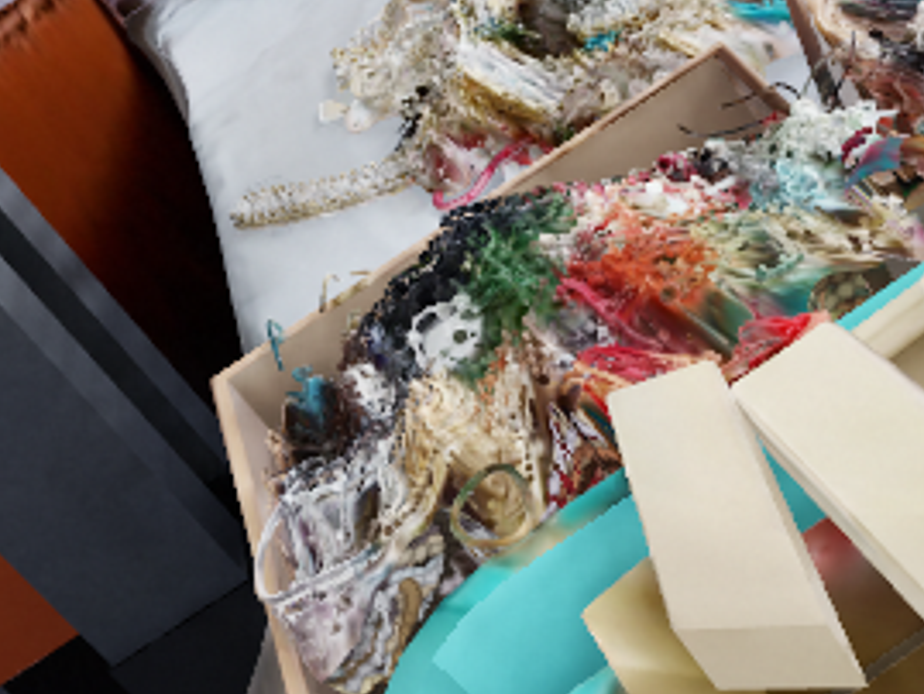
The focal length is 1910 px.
**Question:** The cream block at (750, 640) — how wide is it in reality (inches)? Leave out the unit.
**Answer:** 1.3

**Question:** Of the two, the pearl band at (386, 176) and the narrow cream block at (911, 506), which is closest to the camera?
**Answer:** narrow cream block

**Question:** Report the depth value at the jewelry at (499, 262). Measure in inches. Leave out the unit.
**Answer:** 22.2

